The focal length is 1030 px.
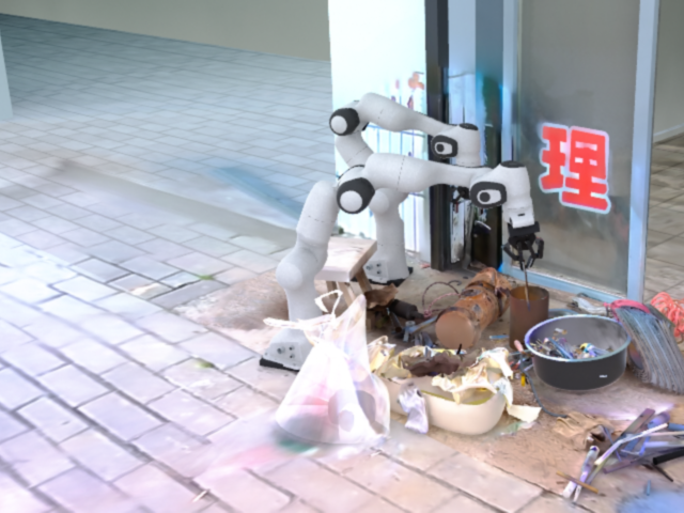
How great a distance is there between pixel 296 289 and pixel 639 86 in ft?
4.456

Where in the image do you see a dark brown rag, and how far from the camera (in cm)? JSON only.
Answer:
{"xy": [447, 359], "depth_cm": 301.8}

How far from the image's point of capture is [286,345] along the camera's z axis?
3401 mm

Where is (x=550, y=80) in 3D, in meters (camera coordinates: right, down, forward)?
(0.771, -0.649, 3.839)

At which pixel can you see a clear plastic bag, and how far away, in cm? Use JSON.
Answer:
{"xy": [329, 415], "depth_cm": 299.1}

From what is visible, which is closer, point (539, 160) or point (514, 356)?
point (514, 356)

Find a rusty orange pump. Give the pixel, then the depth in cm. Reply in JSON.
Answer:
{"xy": [468, 315], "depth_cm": 340.7}

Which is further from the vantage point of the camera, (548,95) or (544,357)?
(548,95)

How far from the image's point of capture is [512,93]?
393.3 centimetres

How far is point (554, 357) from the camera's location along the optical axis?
10.221 feet

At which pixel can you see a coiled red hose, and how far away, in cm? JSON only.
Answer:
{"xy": [675, 313], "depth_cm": 354.9}

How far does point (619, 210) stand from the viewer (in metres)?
3.768

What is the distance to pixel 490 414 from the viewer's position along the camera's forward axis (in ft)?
9.688

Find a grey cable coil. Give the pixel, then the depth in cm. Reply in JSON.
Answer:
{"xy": [654, 360], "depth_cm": 310.5}

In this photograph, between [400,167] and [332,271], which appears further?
[332,271]

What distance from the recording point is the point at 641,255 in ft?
12.146

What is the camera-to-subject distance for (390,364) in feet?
10.530

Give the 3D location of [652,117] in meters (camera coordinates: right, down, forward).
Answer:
(1.062, -0.477, 3.562)

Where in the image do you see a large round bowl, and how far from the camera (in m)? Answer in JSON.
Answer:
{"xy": [602, 330], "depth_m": 3.332}

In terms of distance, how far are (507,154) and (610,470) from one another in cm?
160.6

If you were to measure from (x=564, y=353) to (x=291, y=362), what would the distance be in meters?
0.878

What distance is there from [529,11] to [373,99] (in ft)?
2.160

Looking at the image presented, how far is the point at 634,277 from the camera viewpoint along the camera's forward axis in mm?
3746
